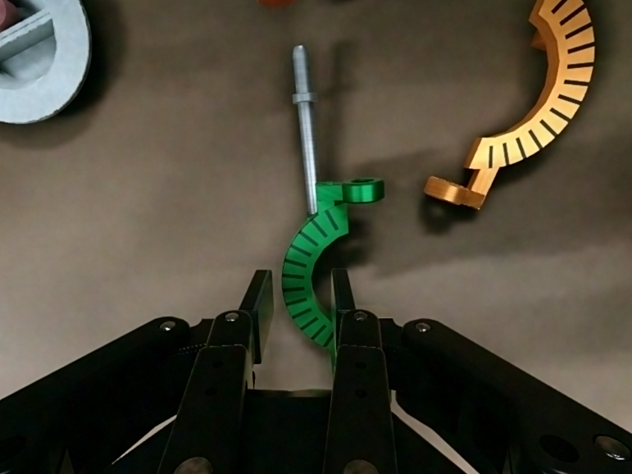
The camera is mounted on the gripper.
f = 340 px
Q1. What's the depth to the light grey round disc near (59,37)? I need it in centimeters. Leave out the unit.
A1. 15.1

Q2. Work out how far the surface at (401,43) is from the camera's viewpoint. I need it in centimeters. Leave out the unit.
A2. 16.0

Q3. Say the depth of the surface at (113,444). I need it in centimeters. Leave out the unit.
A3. 8.5

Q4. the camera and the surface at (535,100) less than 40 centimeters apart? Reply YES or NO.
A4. YES.

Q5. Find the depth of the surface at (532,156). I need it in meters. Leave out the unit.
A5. 0.166

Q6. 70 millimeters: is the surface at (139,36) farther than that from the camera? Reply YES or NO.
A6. YES.

